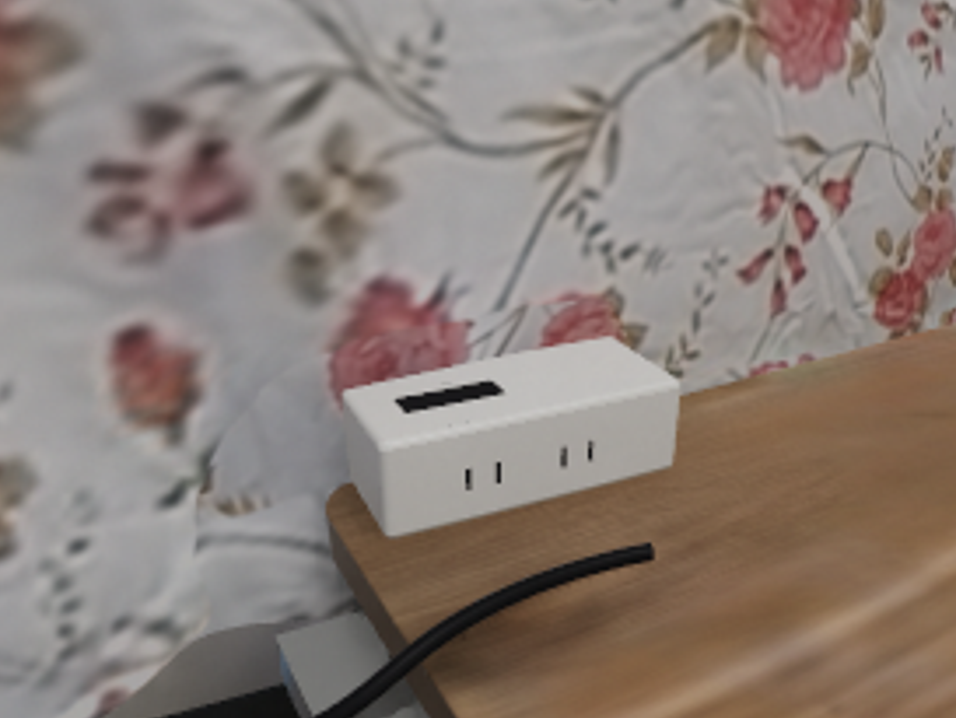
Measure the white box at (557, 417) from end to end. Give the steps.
True size ≈ 13.4 cm
Endpoints: (350, 469), (678, 387)
Apparent size = √((678 − 350)² + (469 − 387)²) = 338 px
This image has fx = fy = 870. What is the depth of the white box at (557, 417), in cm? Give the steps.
Depth = focal length × true size / apparent size = 870 × 13.4 / 338 = 34.5 cm
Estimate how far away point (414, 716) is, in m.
0.272
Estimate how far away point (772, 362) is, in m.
0.457
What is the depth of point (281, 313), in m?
0.316
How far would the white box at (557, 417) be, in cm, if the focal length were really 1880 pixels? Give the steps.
Depth = focal length × true size / apparent size = 1880 × 13.4 / 338 = 74.5 cm
